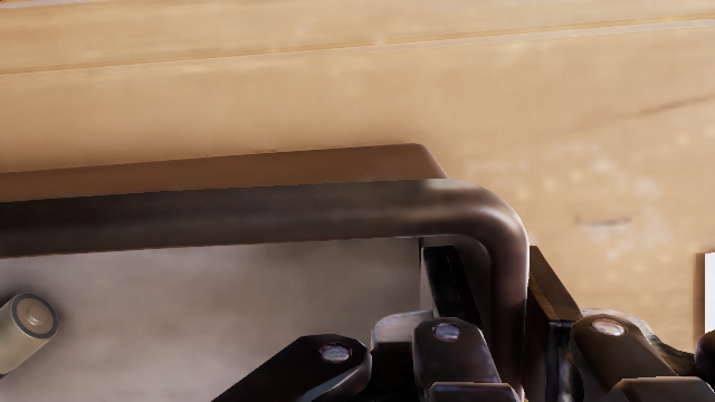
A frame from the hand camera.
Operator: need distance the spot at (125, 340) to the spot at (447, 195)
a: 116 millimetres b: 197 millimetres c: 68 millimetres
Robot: a
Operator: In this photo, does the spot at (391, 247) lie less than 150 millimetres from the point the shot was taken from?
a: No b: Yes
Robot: a
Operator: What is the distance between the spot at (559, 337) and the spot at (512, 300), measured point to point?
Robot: 12 millimetres.
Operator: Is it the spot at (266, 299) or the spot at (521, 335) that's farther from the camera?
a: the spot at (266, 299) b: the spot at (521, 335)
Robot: a
